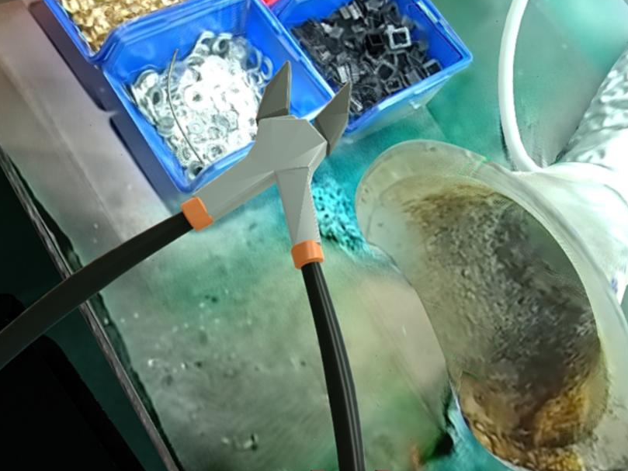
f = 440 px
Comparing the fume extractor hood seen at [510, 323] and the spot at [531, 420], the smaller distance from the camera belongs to the spot at [531, 420].
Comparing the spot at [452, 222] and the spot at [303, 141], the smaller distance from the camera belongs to the spot at [303, 141].
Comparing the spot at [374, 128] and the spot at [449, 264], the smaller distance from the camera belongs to the spot at [449, 264].
